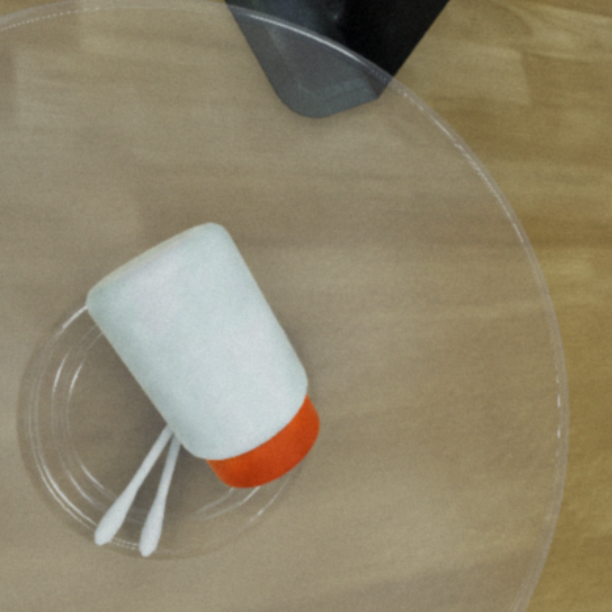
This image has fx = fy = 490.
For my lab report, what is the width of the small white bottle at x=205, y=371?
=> 1.2 inches.
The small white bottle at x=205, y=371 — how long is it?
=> 1.8 inches.
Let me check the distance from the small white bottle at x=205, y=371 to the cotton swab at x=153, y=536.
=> 2.1 inches.
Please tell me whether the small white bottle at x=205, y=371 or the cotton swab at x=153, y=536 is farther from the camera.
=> The cotton swab.
